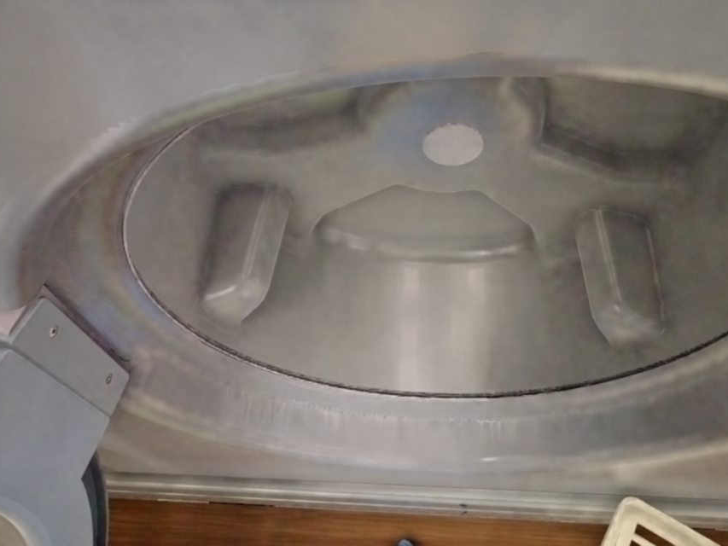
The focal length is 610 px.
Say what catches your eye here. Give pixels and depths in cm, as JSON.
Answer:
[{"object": "cream plastic basket", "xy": [624, 536], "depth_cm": 34.5}]

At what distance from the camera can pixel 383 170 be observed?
27.7 centimetres

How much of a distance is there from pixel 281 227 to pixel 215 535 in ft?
0.715

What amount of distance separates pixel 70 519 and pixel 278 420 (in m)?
0.104

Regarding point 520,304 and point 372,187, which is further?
point 520,304

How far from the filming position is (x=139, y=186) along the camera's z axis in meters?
0.209

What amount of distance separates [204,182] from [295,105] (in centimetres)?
5.6

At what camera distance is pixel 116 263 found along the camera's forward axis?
207 millimetres

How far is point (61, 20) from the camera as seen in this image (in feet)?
0.281

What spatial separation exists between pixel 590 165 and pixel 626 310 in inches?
2.63

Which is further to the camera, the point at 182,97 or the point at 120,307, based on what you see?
the point at 120,307

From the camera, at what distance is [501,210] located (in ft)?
1.065

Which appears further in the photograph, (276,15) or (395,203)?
(395,203)

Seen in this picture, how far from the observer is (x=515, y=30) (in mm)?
83

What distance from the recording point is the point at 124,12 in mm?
84

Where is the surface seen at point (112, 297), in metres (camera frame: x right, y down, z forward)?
(-0.092, 0.009, 0.225)

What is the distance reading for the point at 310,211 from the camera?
1.011ft

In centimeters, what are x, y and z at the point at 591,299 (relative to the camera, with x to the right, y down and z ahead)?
(10.5, 1.2, 28.1)
